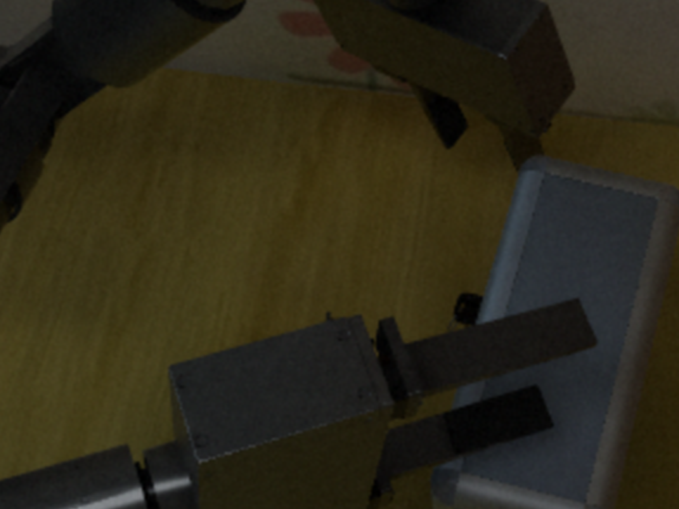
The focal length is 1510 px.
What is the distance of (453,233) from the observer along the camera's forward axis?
1.169 metres

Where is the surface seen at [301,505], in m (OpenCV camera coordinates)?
(-0.017, 0.115, 0.701)

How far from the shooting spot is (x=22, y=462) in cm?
111.7

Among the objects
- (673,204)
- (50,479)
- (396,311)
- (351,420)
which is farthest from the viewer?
(396,311)

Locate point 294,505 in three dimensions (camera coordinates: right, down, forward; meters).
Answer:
(-0.020, 0.115, 0.697)

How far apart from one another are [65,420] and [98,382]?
0.036 meters

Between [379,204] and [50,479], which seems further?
[379,204]

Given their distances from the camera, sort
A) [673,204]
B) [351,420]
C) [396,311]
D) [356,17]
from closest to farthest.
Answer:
[351,420] < [673,204] < [356,17] < [396,311]

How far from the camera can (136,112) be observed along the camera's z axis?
1236 millimetres

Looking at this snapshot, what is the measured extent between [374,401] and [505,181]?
23.17 inches

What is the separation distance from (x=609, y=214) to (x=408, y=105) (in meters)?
0.394

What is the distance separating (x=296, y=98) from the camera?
48.45 inches

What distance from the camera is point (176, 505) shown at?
0.667 m

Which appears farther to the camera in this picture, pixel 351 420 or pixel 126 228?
pixel 126 228

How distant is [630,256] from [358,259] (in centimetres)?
35.9

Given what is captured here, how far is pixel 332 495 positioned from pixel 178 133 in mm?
575

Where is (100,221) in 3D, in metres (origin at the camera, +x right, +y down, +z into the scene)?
(-0.185, -0.026, 1.196)

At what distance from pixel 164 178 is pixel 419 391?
2.019ft

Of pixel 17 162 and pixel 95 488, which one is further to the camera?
pixel 17 162

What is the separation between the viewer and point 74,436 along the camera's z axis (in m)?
1.123

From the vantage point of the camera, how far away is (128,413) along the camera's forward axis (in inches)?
44.38

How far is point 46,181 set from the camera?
1.215 meters

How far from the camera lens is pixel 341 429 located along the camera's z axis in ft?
2.050
